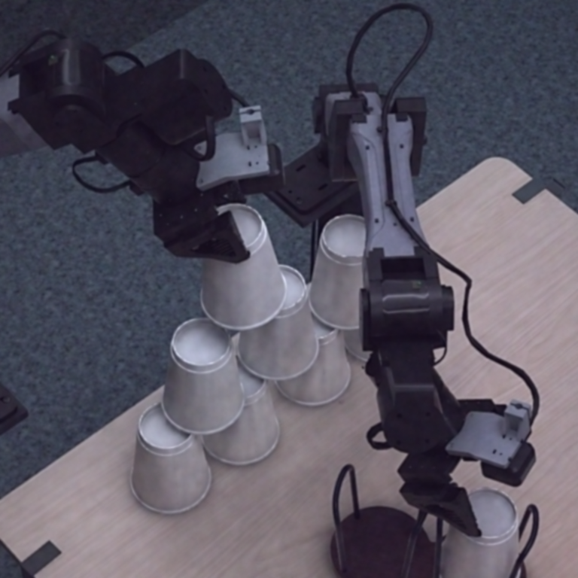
**From the camera's point of view, how much farther is the spot at pixel (536,177) than the spot at pixel (536,493)?**
1.12 m

**From the camera's point of view, how much farther is the spot at pixel (511,533) than the spot at pixel (36,121)?**
0.25 m

**How far do you reckon the spot at pixel (370,470) is from the cup holder near (400,547)?**
0.11 m

**Give the depth of the spot at pixel (199,329) relative to the camera.**
1.85 m

